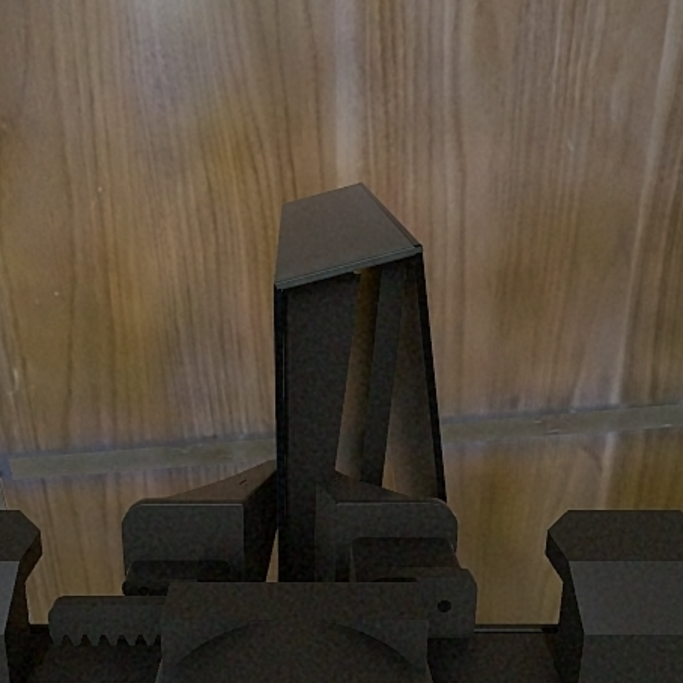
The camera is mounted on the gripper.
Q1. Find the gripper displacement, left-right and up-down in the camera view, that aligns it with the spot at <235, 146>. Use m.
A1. 0.031 m to the left / 0.113 m up

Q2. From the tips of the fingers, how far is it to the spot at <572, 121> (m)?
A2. 0.249 m

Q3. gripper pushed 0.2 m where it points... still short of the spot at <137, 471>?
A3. no

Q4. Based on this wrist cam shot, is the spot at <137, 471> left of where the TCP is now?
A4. yes

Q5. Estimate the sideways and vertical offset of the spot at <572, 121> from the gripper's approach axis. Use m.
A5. 0.152 m to the right / 0.126 m up

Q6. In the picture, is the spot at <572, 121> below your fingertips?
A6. no

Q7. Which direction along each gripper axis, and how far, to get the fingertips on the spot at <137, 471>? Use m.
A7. 0.097 m to the left / 0.085 m down / 0.155 m forward

